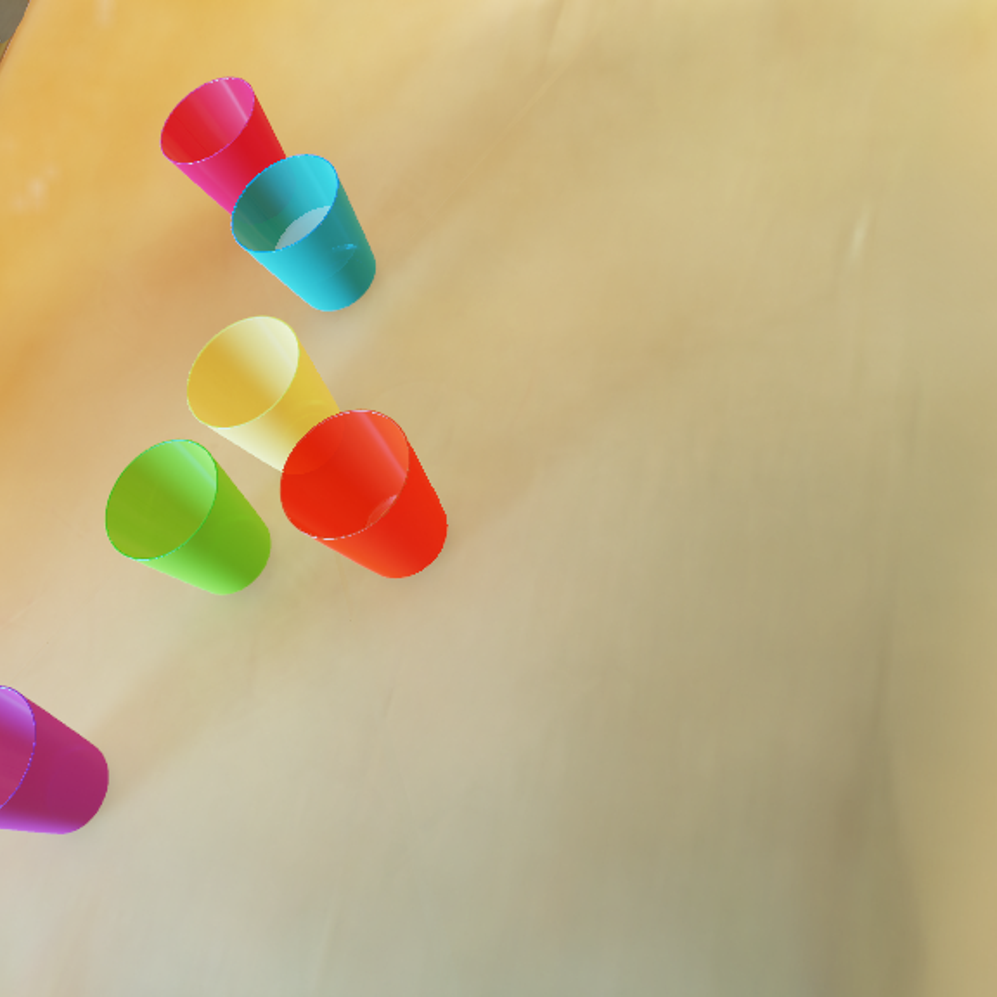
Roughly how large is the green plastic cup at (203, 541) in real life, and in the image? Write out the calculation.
True size ≈ 10.2 cm
Edges: (127, 465), (247, 585)
Size in pixels = sqrt((247 - 127)^2 + (585 - 465)^2) = 170 px
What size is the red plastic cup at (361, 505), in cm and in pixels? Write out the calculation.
True size ≈ 10.0 cm
Edges: (318, 423), (399, 577)
Size in pixels = sqrt((399 - 318)^2 + (577 - 423)^2) = 174 px
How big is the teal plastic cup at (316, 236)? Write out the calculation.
True size ≈ 10.4 cm
Edges: (256, 175), (368, 288)
Size in pixels = sqrt((368 - 256)^2 + (288 - 175)^2) = 159 px
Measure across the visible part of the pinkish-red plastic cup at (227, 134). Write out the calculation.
True size ≈ 7.2 cm
Edges: (187, 176), (259, 102)
Size in pixels = sqrt((259 - 187)^2 + (176 - 102)^2) = 103 px
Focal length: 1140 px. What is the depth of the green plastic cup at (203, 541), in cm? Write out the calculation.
Depth = focal length * true size / size in pixels = 1140 * 10.2 / 170 = 68.4 cm
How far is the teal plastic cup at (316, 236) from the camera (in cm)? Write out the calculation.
Depth = focal length * true size / size in pixels = 1140 * 10.4 / 159 = 74.6 cm
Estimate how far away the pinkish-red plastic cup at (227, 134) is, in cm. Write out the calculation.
Depth = focal length * true size / size in pixels = 1140 * 7.2 / 103 = 79.7 cm
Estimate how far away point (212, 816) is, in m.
0.647
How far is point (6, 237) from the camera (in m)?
0.992
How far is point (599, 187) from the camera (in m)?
0.729
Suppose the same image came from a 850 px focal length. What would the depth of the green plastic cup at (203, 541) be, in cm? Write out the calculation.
Depth = focal length * true size / size in pixels = 850 * 10.2 / 170 = 51.0 cm
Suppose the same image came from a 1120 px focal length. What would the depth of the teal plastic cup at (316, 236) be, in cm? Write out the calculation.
Depth = focal length * true size / size in pixels = 1120 * 10.4 / 159 = 73.3 cm
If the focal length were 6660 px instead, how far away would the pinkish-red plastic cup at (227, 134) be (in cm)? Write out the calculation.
Depth = focal length * true size / size in pixels = 6660 * 7.2 / 103 = 465.6 cm
